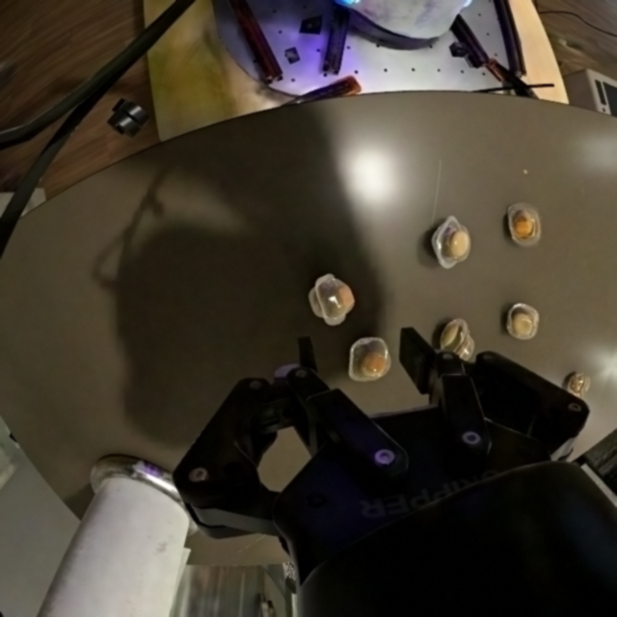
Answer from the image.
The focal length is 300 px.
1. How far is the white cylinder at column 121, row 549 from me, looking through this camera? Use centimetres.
20.5
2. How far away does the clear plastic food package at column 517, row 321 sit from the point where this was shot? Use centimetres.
26.4
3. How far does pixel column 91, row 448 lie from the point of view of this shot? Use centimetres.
31.5
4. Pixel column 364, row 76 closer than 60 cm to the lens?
Yep
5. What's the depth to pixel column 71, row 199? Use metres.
0.223
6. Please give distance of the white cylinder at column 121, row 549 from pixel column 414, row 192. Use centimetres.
46.1
